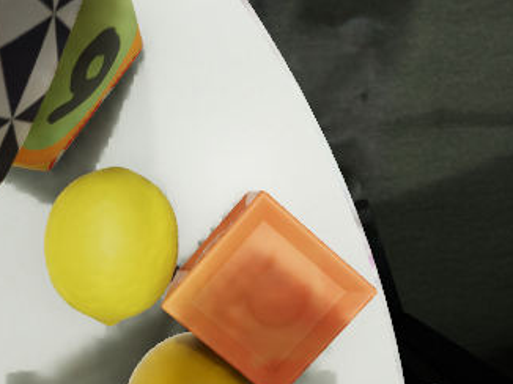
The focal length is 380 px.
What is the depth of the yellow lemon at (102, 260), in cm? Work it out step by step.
True size ≈ 5.6 cm
Edge pixels: (77, 311), (144, 177)
Size in pixels = √((144 - 77)² + (311 - 177)²) = 150 px
Depth = focal length × true size / size in pixels = 380 × 5.6 / 150 = 14.2 cm
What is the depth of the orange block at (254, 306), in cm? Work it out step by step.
True size ≈ 5.3 cm
Edge pixels: (215, 352), (317, 236)
Size in pixels = √((317 - 215)² + (352 - 236)²) = 154 px
Depth = focal length × true size / size in pixels = 380 × 5.3 / 154 = 13.1 cm
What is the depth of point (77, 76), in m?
0.131
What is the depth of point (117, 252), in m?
0.128
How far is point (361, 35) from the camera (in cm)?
86.7
